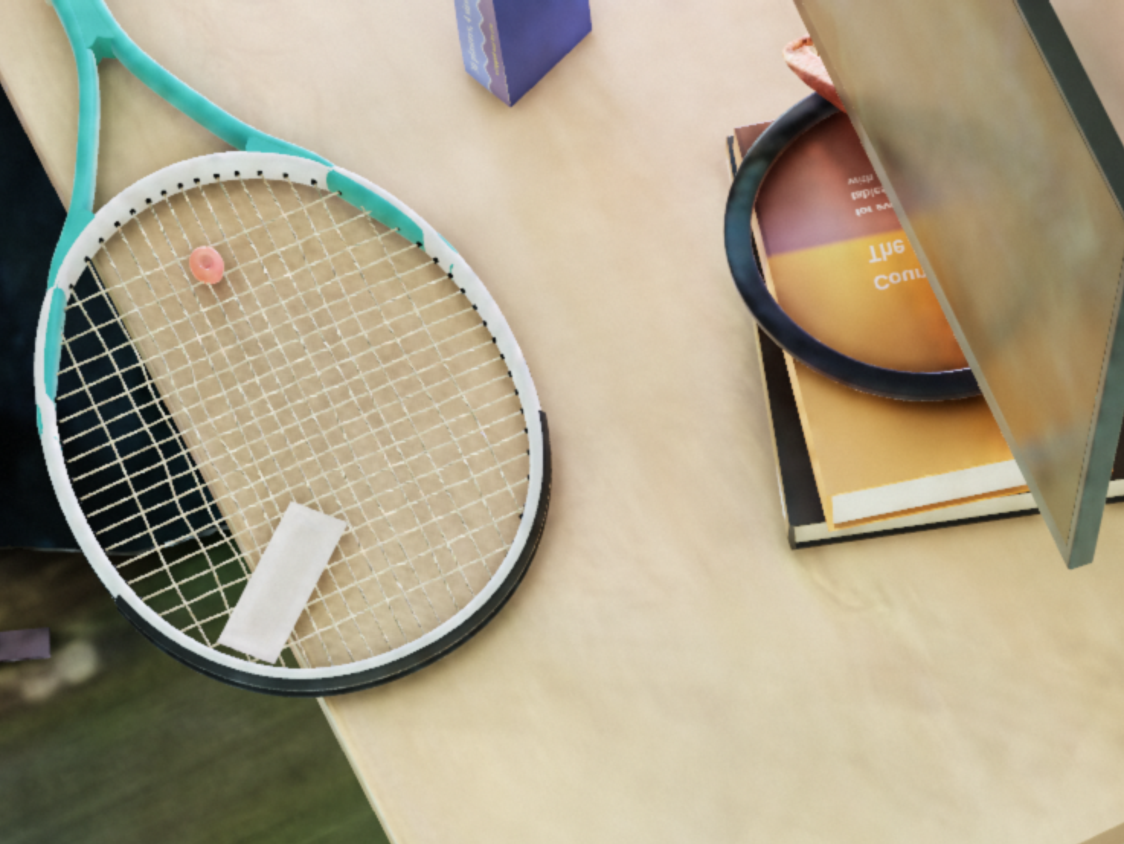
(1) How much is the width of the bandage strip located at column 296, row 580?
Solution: 0.1 feet
